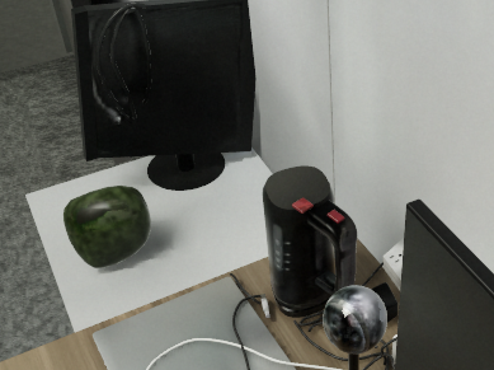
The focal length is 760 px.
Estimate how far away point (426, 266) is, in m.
0.53
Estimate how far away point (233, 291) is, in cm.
115.3
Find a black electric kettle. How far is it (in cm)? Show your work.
Pixel: (300, 271)
Edge pixels: (305, 165), (319, 311)
Span in pixels = sqrt((319 - 305)^2 + (311 - 165)^2) = 147 px
Real span ≈ 22.1 cm
Distance = focal length * real span / span in pixels = 760 * 22.1 / 147 = 114.3 cm
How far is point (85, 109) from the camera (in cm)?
150.5
